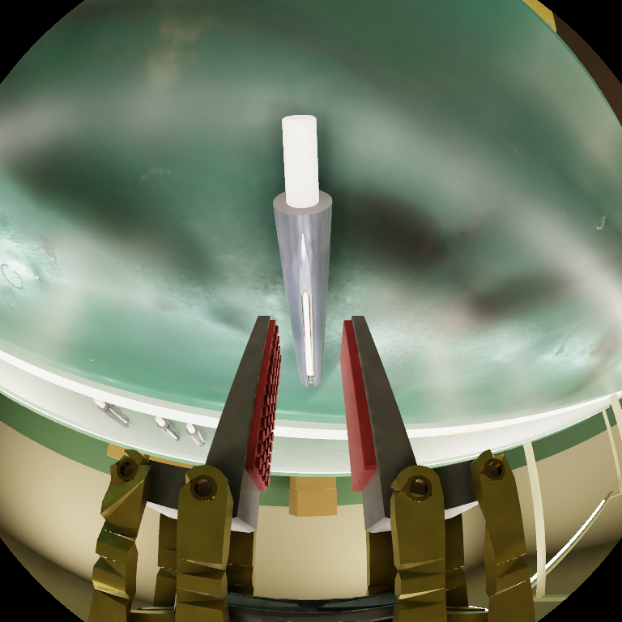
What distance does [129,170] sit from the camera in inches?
2.42

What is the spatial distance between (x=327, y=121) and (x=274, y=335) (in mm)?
70

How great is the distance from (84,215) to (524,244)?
0.176 meters

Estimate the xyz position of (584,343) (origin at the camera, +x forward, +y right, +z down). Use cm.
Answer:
(15.6, 26.2, 3.1)

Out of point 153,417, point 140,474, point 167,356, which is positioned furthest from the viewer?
point 153,417

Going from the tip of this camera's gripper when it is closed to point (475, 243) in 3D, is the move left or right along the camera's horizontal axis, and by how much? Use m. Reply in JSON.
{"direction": "right", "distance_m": 0.062}

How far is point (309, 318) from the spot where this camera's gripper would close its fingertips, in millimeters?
10

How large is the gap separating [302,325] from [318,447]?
367 mm

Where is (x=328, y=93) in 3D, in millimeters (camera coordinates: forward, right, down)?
(50, 4, -54)

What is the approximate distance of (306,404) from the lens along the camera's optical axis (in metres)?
0.210

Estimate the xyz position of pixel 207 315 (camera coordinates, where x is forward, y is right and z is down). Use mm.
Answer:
(118, -48, 2)

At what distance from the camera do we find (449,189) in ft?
0.228

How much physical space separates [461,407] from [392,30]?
311 millimetres

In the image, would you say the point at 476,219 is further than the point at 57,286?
No

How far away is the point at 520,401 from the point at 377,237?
352mm

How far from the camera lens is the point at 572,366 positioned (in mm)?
196

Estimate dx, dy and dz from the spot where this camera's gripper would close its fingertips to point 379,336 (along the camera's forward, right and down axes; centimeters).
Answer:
(3.1, 3.5, 0.0)

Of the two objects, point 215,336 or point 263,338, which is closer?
point 263,338

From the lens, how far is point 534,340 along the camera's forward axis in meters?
0.143

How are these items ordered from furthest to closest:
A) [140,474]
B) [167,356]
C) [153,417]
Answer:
[153,417], [167,356], [140,474]

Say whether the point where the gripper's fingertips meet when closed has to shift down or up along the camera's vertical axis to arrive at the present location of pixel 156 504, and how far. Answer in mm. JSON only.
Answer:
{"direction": "down", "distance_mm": 31}

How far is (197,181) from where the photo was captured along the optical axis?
0.224 feet

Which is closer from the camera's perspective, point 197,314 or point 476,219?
point 476,219

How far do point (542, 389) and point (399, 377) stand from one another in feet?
0.857

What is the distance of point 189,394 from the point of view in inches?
7.91

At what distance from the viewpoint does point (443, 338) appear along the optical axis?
13.5 cm

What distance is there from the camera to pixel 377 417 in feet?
0.203
